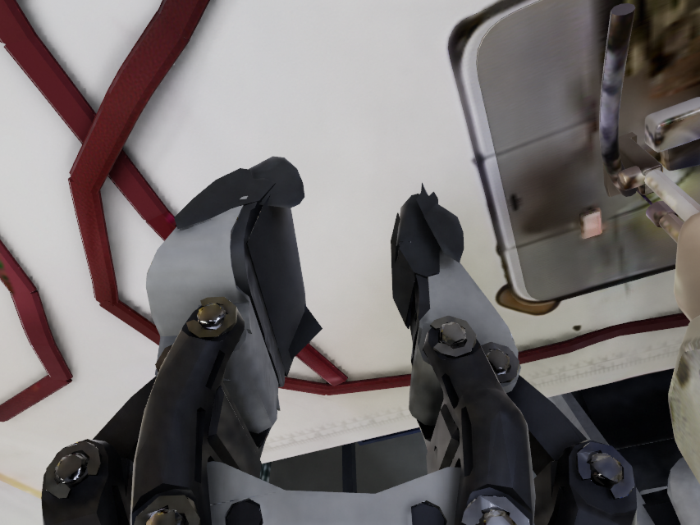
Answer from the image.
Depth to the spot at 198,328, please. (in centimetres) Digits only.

7.6

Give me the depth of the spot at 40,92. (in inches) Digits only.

7.4

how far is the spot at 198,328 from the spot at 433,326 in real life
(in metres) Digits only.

0.043

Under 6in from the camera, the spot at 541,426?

yep

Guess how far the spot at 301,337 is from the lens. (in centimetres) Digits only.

12.6

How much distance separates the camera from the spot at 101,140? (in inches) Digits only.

7.6

